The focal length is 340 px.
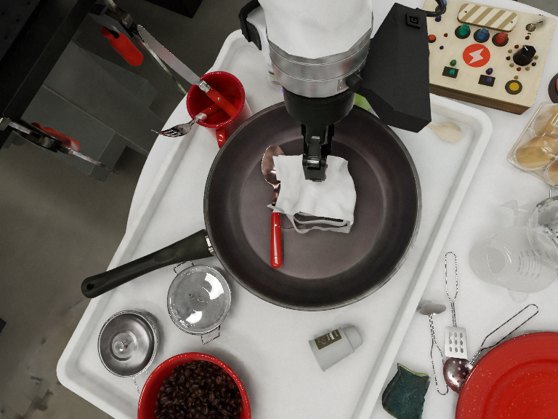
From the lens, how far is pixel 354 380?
499 mm

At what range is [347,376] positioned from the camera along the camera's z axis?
50.1 cm

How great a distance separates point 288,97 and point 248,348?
14.89 inches

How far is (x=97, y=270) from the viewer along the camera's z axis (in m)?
1.372

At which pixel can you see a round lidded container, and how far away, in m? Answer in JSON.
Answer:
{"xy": [190, 302], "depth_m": 0.513}

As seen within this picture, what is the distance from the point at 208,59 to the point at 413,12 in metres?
1.280

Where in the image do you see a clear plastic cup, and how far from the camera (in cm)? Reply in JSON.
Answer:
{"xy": [511, 254], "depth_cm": 49.7}

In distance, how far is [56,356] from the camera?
1.338 metres

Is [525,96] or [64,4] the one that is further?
[525,96]

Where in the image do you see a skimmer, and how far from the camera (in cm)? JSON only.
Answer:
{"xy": [461, 381], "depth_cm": 47.6}

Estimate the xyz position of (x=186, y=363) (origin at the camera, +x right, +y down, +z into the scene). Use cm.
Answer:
(-13.9, 23.1, 51.7)

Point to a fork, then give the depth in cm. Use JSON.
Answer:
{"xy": [203, 116], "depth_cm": 52.2}

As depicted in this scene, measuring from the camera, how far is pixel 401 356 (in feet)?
1.636

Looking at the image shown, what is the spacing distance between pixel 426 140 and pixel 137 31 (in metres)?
0.462

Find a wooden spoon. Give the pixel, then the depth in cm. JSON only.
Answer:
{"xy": [450, 127], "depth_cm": 53.6}

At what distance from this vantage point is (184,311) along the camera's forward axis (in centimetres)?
51.4

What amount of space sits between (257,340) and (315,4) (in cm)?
45.5

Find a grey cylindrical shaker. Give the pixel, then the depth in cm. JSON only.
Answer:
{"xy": [344, 346], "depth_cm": 47.1}

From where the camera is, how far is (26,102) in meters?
0.438

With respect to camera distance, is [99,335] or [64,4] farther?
[99,335]

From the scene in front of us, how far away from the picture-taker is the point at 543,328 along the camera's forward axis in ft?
1.571

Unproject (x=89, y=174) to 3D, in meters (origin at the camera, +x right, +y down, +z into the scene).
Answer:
(-0.663, -0.123, 1.199)

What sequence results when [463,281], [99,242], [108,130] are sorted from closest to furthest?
[463,281] < [108,130] < [99,242]
